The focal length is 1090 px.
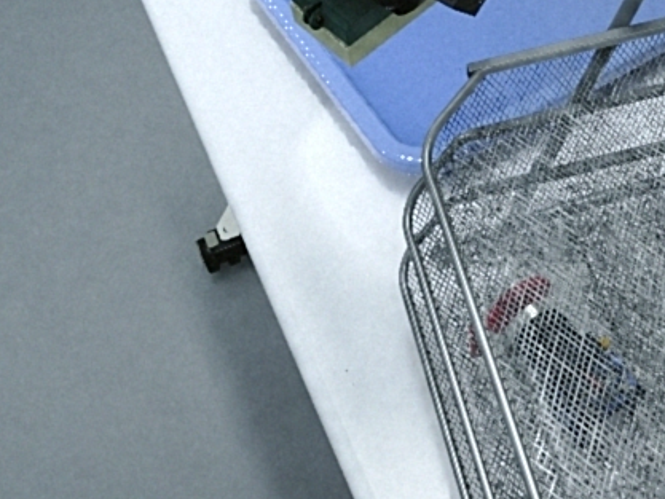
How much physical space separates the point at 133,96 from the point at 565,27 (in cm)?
115.6

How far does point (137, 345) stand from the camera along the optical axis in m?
1.60

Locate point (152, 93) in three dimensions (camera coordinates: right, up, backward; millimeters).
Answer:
(-304, 264, -1838)

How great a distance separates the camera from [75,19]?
1.94m

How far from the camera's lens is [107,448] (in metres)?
1.52

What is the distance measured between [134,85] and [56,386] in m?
0.55

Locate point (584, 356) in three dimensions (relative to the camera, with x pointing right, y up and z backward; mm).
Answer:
(115, -48, -502)

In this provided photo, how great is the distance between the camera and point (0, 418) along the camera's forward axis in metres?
1.56

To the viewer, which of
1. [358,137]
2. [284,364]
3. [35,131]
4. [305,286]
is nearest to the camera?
[305,286]

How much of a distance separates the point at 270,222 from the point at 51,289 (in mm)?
990

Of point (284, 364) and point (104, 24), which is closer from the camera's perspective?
point (284, 364)

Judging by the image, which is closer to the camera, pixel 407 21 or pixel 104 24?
pixel 407 21

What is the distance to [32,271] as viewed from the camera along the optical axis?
167.9 cm

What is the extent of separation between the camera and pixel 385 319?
702 mm

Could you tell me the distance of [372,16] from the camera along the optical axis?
48.5cm

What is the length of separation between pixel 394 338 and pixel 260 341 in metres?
0.90

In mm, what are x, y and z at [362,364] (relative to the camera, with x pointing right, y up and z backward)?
(19, -71, -688)

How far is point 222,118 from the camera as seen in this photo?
79.9cm

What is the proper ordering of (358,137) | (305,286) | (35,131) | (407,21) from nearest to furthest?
(407,21) → (305,286) → (358,137) → (35,131)

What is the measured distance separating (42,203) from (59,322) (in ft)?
0.73

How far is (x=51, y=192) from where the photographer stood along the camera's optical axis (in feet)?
5.75

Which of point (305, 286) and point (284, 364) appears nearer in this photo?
point (305, 286)

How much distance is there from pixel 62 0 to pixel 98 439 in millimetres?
855
